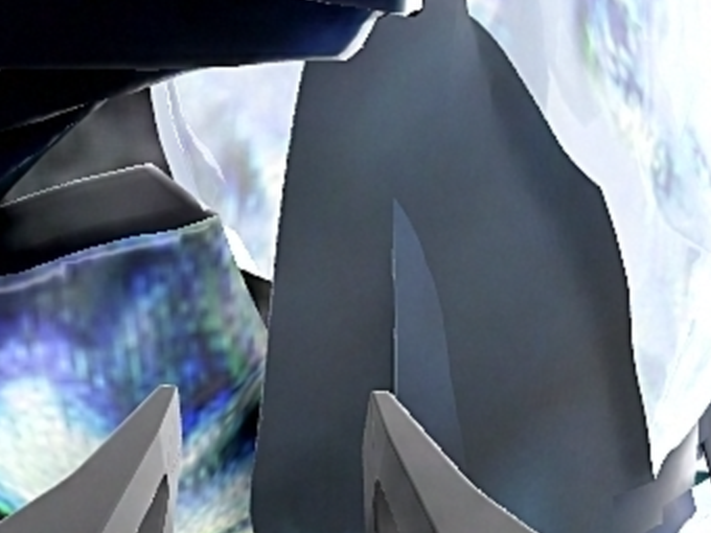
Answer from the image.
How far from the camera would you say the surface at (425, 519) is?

approximately 7.1 cm

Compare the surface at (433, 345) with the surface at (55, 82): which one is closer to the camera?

the surface at (55, 82)

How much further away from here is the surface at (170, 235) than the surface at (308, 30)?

approximately 2.9 cm

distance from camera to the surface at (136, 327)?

approximately 11.1 cm

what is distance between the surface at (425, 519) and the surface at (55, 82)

approximately 7.6 cm

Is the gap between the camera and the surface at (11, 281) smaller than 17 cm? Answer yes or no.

yes

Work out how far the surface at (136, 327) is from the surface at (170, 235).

approximately 1.8 cm

